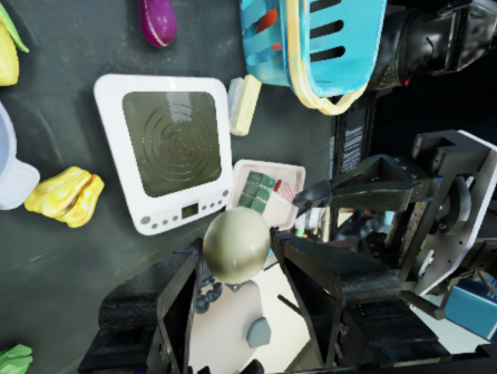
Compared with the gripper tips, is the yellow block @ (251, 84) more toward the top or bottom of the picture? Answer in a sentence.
The yellow block @ (251, 84) is closer to the top edge than the gripper tips.
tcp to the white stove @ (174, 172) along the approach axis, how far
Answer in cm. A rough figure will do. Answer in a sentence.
For the fingertips to be even with the white stove @ (174, 172), the arm must advance 13 cm.
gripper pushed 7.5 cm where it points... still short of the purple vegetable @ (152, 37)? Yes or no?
Yes.
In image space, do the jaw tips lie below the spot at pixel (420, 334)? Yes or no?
No.
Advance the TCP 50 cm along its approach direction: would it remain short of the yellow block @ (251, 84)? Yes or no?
No.
